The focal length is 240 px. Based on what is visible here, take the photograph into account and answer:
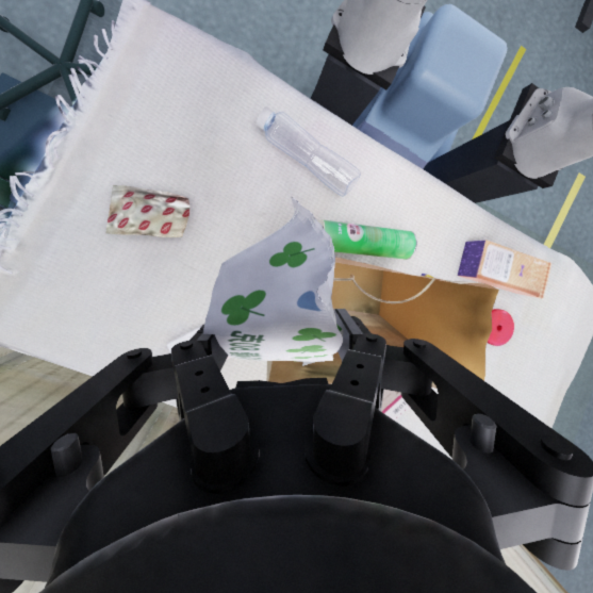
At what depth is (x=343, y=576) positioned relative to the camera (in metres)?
0.023

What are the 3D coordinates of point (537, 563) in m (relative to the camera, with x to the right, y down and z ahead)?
(0.553, 0.589, 0.693)

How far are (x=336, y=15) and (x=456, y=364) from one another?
709 mm

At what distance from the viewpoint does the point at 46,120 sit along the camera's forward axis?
35.66 inches

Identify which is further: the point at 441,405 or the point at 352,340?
the point at 352,340

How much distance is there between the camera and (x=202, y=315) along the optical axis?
520 mm

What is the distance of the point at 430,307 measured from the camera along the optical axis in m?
0.427

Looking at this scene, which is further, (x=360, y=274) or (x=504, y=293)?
(x=504, y=293)

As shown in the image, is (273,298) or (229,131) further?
(229,131)

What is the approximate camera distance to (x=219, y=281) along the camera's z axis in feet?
0.392

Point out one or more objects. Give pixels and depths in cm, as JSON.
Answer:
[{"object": "green chip canister", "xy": [393, 240], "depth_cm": 49.7}, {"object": "clear water bottle", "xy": [329, 173], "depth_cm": 45.4}, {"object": "foil snack packet", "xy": [157, 220], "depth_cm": 43.9}, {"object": "orange cookie box", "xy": [506, 261], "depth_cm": 56.8}]

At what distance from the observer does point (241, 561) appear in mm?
24

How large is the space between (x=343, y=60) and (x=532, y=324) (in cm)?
82.1

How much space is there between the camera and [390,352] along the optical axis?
11.2 cm

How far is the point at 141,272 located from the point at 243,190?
26.4 cm

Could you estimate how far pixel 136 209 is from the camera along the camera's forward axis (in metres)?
0.430

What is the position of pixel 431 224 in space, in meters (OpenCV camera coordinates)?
(0.327, -0.193, 0.576)

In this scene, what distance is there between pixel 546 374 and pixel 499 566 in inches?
38.16
